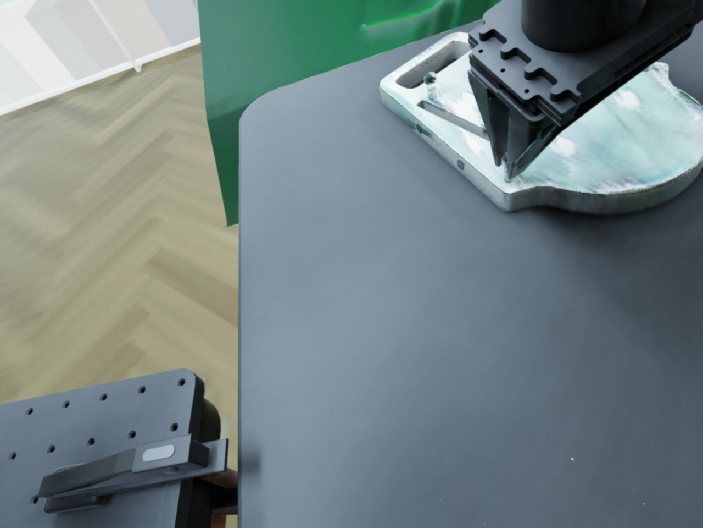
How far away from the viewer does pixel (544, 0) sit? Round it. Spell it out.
Twenty centimetres.
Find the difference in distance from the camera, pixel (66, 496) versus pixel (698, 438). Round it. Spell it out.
Three centimetres.
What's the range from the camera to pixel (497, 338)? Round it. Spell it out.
Twenty-seven centimetres.
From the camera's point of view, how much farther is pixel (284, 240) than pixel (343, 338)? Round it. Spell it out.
Seven centimetres.
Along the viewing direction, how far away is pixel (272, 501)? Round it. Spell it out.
Twenty-five centimetres.
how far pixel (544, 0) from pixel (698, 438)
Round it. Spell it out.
Twenty-three centimetres.
